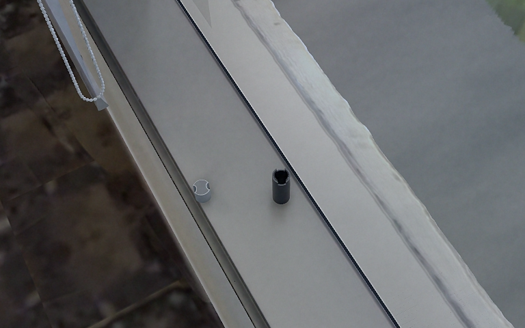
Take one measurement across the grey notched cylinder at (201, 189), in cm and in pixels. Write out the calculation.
Real span ~ 3.2 cm
Opposite edges: (199, 179), (204, 202)
Span in the image = sqrt((204 - 199)**2 + (202 - 179)**2) = 24 px
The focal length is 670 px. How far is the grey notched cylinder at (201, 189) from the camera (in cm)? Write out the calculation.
Depth = focal length * real span / span in the image = 670 * 3.2 / 24 = 89.3 cm
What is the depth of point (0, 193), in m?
2.104
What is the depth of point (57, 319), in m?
1.898
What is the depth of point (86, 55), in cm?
198.1
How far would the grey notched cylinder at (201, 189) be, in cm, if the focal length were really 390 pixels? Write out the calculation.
Depth = focal length * real span / span in the image = 390 * 3.2 / 24 = 52.0 cm
